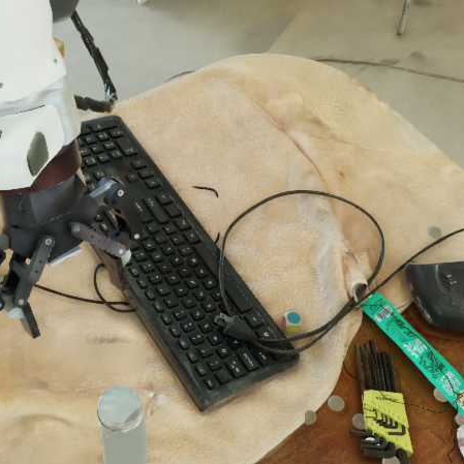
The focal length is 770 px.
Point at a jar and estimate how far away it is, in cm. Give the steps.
Pixel: (123, 446)
Endpoints: (102, 449), (146, 444)
Span in pixels = √((146 − 102)² + (449 − 444)²) = 44 px
Physical span ≈ 4.3 cm
Depth = focal length × physical span / span in pixels = 770 × 4.3 / 44 = 75.2 cm
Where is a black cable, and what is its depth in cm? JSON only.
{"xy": [235, 327], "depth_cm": 86.3}
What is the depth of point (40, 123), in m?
0.534
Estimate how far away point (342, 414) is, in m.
0.872
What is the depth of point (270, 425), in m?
0.843
